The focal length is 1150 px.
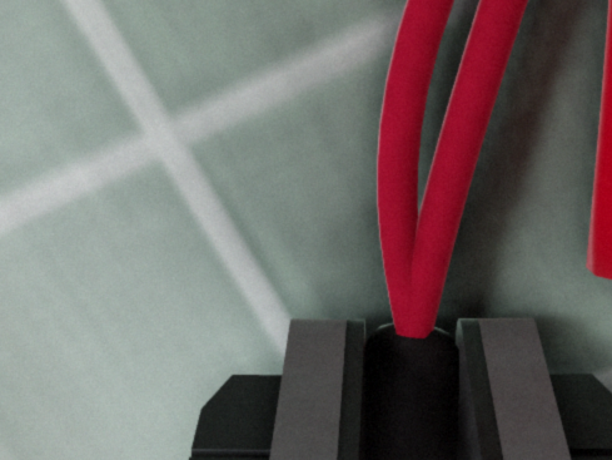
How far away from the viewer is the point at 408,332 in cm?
10.2

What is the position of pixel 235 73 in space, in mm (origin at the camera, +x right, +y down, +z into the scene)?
(-6, -14, 104)

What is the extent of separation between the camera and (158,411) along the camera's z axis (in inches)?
4.93

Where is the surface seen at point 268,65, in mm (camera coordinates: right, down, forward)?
(-3, -15, 103)

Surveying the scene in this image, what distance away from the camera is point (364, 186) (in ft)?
0.350

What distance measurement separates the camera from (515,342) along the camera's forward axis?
9.8 centimetres

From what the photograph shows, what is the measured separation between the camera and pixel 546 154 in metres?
0.101

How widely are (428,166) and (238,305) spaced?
25mm

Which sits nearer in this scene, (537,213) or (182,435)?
(537,213)

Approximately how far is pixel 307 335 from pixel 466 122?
0.93 inches

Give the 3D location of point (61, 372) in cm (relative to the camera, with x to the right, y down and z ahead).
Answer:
(-2.6, 1.5, 12.6)

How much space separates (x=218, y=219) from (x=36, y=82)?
2.1 centimetres

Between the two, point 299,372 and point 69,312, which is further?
point 69,312

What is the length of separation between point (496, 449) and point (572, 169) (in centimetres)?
2.8

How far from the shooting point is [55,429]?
0.130m

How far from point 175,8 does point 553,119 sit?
35 millimetres

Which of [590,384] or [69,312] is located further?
[69,312]

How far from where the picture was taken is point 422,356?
0.336 feet

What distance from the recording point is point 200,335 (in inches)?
4.69

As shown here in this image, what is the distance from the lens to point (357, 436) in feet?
0.288
